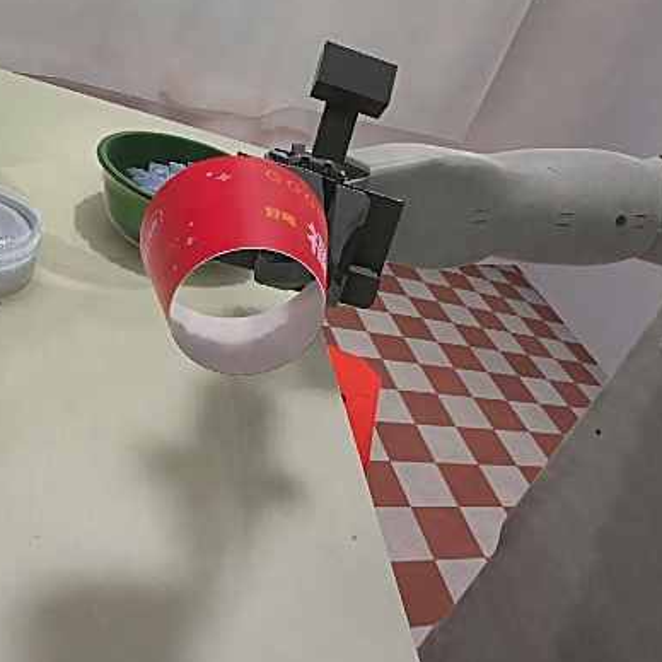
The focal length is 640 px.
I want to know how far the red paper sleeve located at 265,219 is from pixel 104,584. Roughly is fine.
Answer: About 21 cm.
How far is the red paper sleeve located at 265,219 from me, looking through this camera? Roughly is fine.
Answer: I'd estimate 24 cm.
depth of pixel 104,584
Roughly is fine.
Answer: About 33 cm.
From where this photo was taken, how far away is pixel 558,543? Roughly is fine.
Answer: Depth: 44 cm.
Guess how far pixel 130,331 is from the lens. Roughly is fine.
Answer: I'd estimate 49 cm.
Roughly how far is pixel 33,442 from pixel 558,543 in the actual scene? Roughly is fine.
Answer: Estimated: 34 cm.
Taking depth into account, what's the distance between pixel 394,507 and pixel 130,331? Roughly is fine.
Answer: Roughly 115 cm in a straight line.
